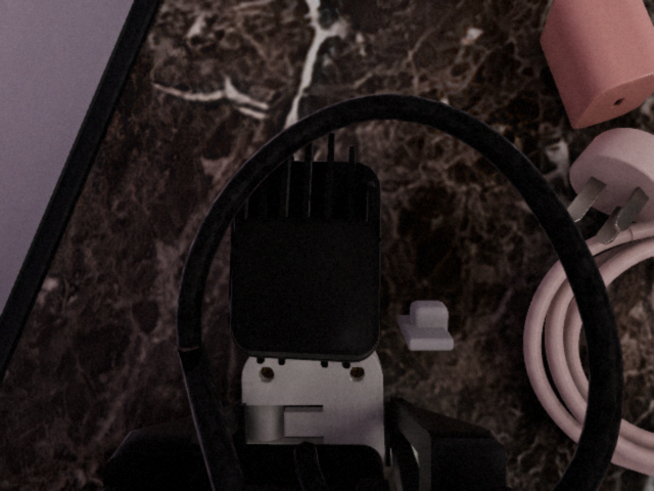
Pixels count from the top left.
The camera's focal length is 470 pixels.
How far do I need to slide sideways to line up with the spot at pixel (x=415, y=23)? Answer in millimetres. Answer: Just about 47 mm to the right.
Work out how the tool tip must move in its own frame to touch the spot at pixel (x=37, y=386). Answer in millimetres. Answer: In the gripper frame, the offset from the fingertips to the spot at pixel (x=37, y=386) is 154 mm to the left, 16 mm down and 54 mm forward.
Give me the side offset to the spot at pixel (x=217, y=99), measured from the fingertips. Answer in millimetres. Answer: Approximately 54 mm to the left.
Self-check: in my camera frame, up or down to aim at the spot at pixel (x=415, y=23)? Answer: Shift up, then it points at the spot at pixel (x=415, y=23).
